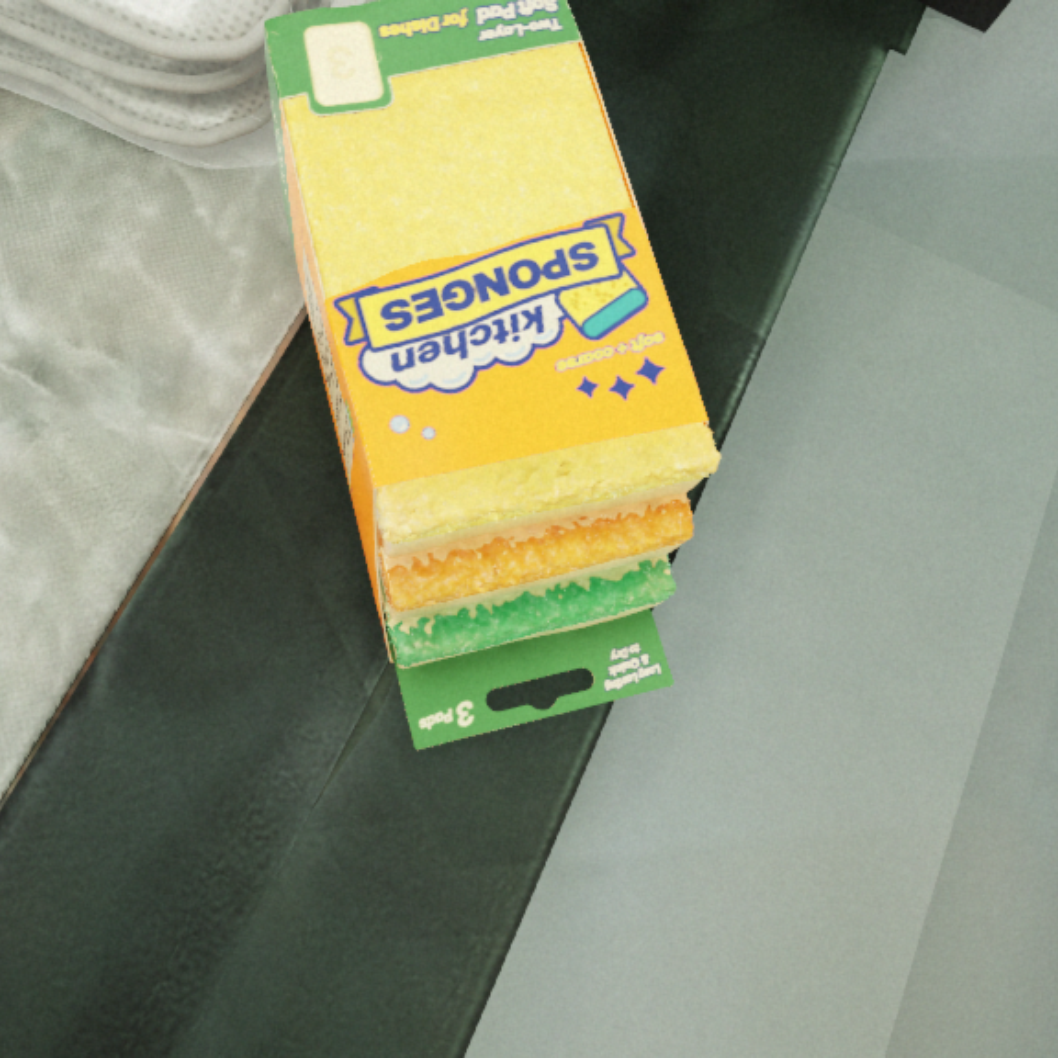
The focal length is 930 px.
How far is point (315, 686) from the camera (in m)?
0.23
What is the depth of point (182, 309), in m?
0.26
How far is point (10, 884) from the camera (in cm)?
21.3
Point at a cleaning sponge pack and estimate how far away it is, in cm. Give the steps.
Pixel: (483, 168)
Edges: (325, 388), (670, 307)
Size in the image = √((670 - 325)² + (388 - 307)²) = 354 px
Physical size ≈ 7.7 cm
Distance from the camera = focal length × physical size / size in the image = 930 × 7.7 / 354 = 20.2 cm
